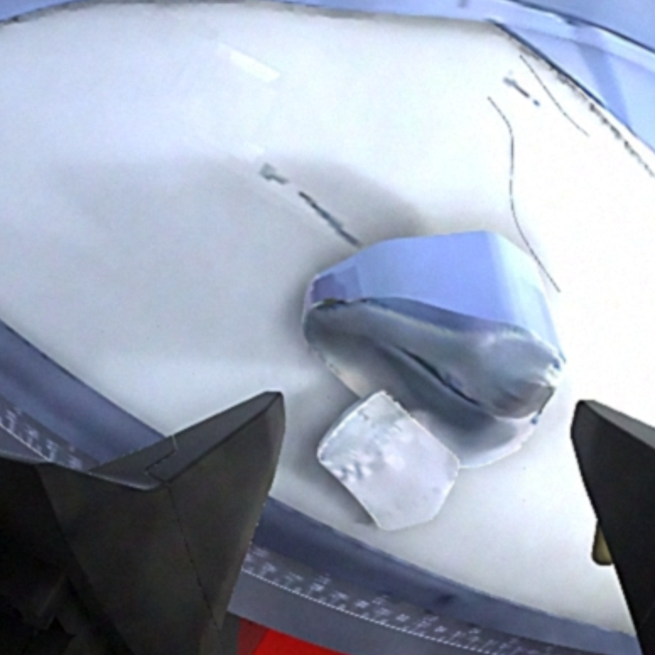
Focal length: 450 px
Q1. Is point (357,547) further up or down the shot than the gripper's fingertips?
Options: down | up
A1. down

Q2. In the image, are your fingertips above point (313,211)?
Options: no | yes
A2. no

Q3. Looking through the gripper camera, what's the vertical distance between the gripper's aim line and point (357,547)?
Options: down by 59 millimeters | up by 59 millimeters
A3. down by 59 millimeters

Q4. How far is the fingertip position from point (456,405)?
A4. 9 millimeters.

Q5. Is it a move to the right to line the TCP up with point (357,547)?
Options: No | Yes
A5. No

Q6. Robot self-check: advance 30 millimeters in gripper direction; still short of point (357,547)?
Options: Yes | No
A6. No

